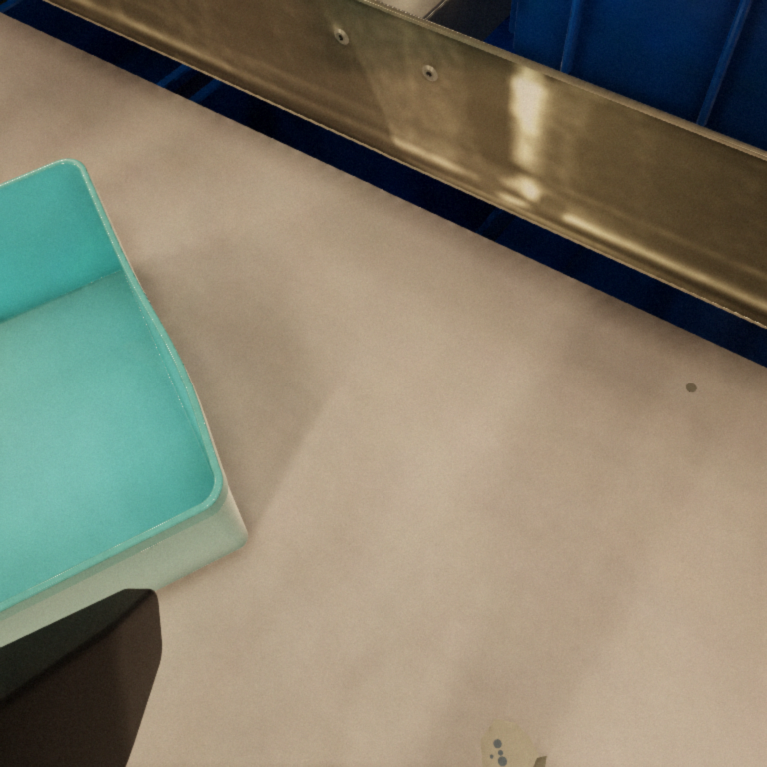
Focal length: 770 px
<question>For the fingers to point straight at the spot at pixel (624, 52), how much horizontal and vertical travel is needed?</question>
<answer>8.6 cm right / 12.2 cm up</answer>
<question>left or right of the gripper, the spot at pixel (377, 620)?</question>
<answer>Left</answer>
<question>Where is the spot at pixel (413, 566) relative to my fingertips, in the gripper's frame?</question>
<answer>0.7 cm left / 13.6 cm down / 29.0 cm forward</answer>
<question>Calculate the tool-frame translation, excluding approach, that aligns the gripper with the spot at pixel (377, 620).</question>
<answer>2.6 cm left / 15.9 cm down</answer>
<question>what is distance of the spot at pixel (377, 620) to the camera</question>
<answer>40.6 cm</answer>
